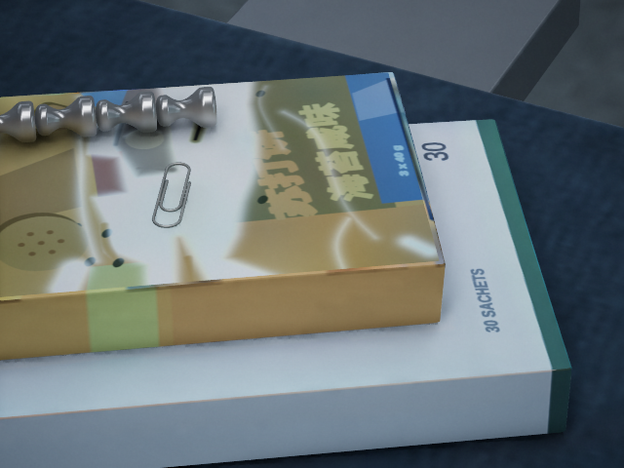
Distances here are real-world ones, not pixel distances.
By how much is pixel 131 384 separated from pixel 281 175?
0.073m

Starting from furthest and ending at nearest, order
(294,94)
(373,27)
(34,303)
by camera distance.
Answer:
1. (373,27)
2. (294,94)
3. (34,303)

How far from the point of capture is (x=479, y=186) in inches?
26.22

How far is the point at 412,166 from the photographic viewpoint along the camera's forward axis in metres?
0.639

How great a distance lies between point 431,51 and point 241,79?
101 millimetres

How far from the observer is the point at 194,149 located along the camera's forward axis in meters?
0.646

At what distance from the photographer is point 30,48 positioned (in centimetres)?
76.5

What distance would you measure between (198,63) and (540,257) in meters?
0.140

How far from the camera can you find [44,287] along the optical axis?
0.599 metres

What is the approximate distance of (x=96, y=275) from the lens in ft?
1.978

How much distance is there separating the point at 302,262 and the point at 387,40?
0.241m

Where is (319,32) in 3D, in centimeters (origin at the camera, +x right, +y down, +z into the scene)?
(0.3, -6.9, 83.8)

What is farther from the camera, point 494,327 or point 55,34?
point 55,34

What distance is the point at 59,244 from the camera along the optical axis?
0.613m

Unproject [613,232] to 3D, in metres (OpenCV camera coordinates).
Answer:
(0.085, 0.000, 0.687)

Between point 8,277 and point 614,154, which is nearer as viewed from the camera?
point 8,277

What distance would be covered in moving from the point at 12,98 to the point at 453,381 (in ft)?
0.498

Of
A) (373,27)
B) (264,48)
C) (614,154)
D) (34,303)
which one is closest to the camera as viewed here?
(34,303)

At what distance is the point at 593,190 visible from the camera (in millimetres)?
703

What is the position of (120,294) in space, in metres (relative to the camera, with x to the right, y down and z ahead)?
(-0.047, 0.015, 0.599)

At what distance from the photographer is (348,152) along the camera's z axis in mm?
644

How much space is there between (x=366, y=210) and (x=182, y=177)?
0.050m

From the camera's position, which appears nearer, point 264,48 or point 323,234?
point 323,234
